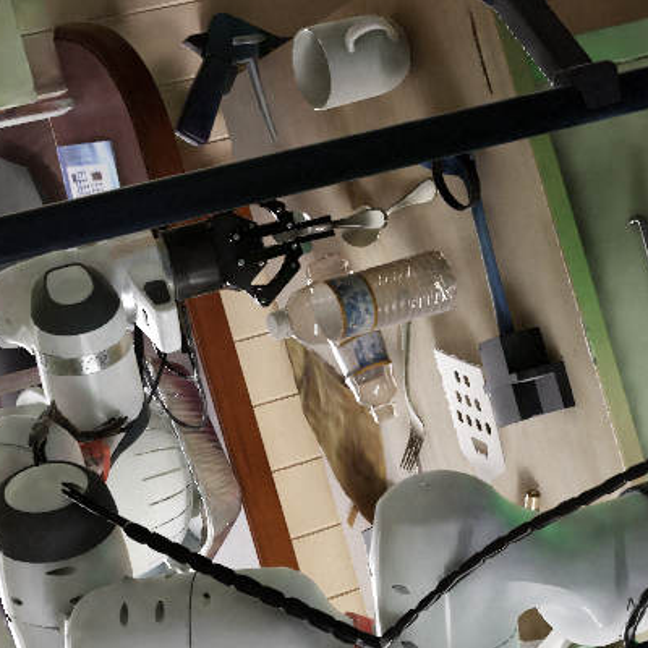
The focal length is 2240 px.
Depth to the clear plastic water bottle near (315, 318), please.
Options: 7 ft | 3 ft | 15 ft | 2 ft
7 ft
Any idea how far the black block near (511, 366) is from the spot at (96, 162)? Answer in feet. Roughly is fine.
2 ft
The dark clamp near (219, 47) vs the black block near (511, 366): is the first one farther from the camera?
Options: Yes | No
Yes
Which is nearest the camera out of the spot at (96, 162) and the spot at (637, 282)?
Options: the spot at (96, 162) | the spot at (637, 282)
the spot at (637, 282)
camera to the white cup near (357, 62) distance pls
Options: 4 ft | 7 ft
7 ft
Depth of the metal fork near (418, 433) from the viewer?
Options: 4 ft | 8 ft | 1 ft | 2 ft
8 ft
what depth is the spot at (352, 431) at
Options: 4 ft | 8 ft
8 ft
